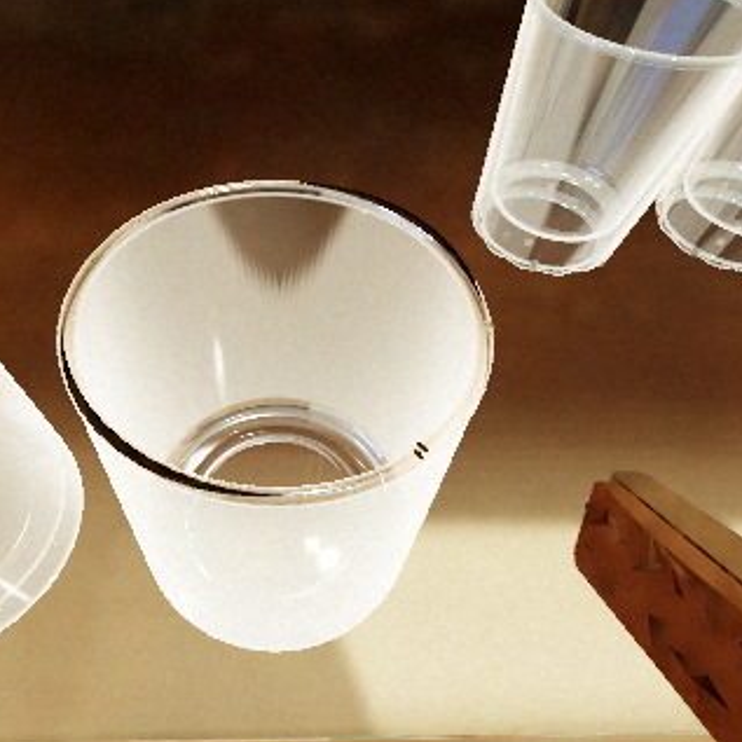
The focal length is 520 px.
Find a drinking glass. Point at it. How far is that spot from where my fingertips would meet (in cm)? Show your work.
Where the fingertips would meet: at (276, 521), depth ≈ 6.4 cm
Drinking glass: at (270, 378), depth ≈ 16.0 cm
Ahead = object depth - fingertip depth = 16.0 - 6.4 = 9.6 cm
Right of the fingertips ≈ -0.6 cm
Down from the fingertips ≈ -2.8 cm
Total distance = √(ahead² + right² + down²) = √(9.6² + (-0.6)² + (-2.8)²) = 10.0 cm
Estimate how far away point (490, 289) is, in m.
0.222
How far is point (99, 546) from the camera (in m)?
0.157
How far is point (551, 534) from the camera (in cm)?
16.4
